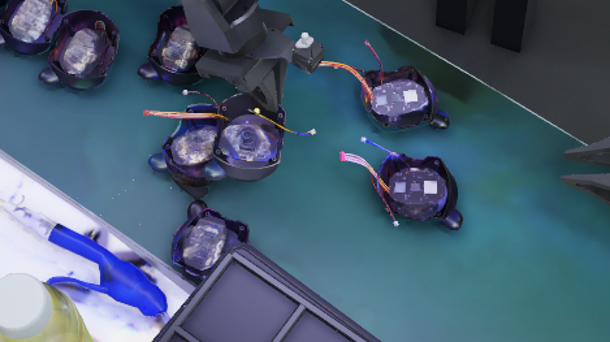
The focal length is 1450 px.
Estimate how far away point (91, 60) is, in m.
1.751
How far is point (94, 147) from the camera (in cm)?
173.0
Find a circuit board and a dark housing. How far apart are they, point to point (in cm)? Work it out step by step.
Circuit board: at (204, 233), depth: about 163.8 cm
Dark housing: at (226, 165), depth: about 159.5 cm
Gap across the image: about 8.3 cm
Depth gap = 163.8 - 159.5 = 4.3 cm
Total distance = sqrt(gap across the image^2 + depth gap^2) = sqrt(8.3^2 + 4.3^2) = 9.3 cm
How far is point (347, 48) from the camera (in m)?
1.769
